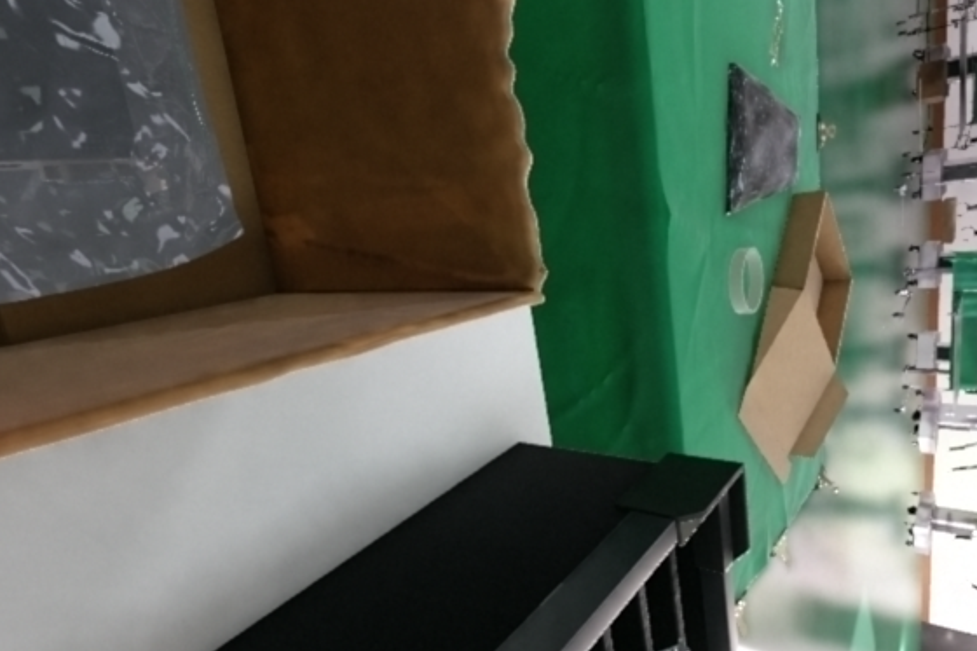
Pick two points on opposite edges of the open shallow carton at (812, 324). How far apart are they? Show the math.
Actual span ≈ 41.9 cm
Edges: (775, 474), (837, 228)
Span in pixels = √((837 − 775)² + (474 − 228)²) = 254 px
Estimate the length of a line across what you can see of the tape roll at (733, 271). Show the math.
Actual span ≈ 8.5 cm
Edges: (745, 248), (745, 314)
Span in pixels = 314 − 248 = 66 px
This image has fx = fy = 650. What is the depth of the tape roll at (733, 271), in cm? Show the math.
Depth = focal length × actual span / span in pixels = 650 × 8.5 / 66 = 83.7 cm
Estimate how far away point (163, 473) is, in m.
0.281
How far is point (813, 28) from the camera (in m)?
1.061
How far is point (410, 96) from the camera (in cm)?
21.9
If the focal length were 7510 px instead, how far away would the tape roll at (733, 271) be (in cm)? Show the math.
Depth = focal length × actual span / span in pixels = 7510 × 8.5 / 66 = 967.2 cm
